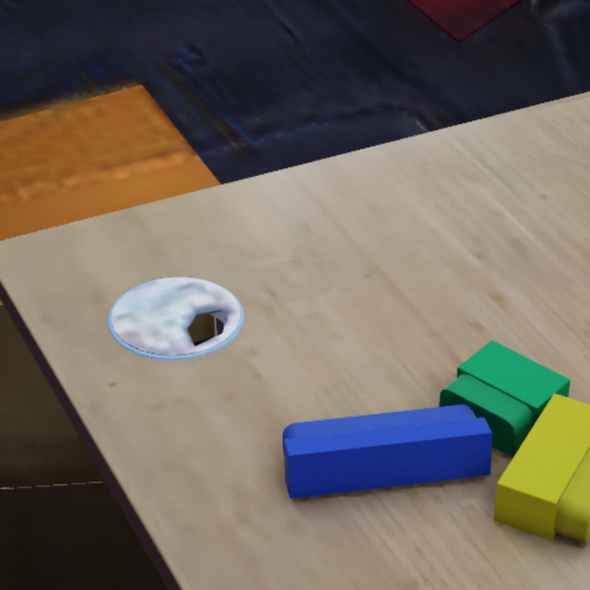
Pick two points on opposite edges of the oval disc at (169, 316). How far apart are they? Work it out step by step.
True size ≈ 8.8 cm
Endpoints: (112, 316), (239, 316)
Size in the image = 239 - 112 = 127 px
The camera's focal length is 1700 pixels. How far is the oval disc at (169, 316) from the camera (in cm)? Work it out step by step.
Distance from the camera = focal length * true size / size in the image = 1700 * 8.8 / 127 = 117.8 cm
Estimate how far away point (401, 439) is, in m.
1.042
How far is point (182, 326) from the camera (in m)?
1.176
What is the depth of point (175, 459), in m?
1.071
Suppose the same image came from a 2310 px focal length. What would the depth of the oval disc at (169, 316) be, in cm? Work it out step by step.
Distance from the camera = focal length * true size / size in the image = 2310 * 8.8 / 127 = 160.1 cm
